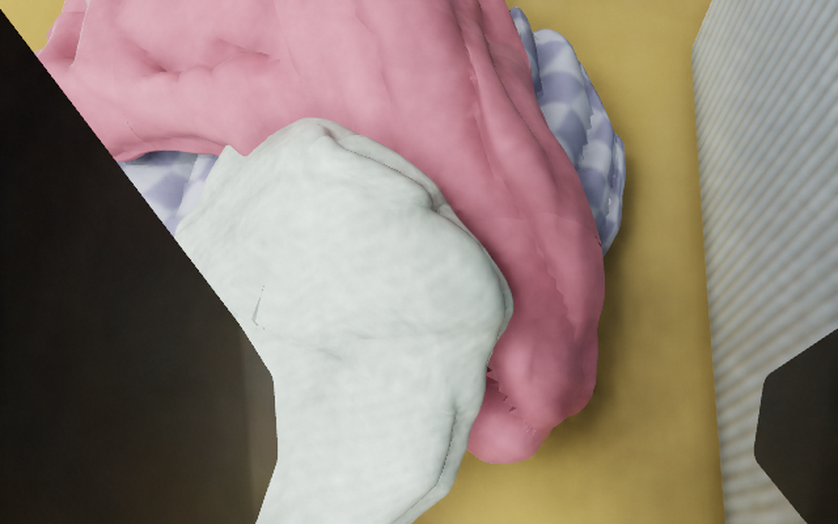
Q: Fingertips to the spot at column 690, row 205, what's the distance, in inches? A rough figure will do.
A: approximately 10 in
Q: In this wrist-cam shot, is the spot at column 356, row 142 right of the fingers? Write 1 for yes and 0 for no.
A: 0
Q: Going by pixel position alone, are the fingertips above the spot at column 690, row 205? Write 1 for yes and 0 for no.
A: 0
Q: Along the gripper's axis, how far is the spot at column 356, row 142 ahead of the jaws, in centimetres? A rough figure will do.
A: approximately 14 cm
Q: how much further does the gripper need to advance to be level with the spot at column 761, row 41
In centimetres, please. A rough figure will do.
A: approximately 18 cm
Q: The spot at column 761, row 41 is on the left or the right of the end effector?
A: right
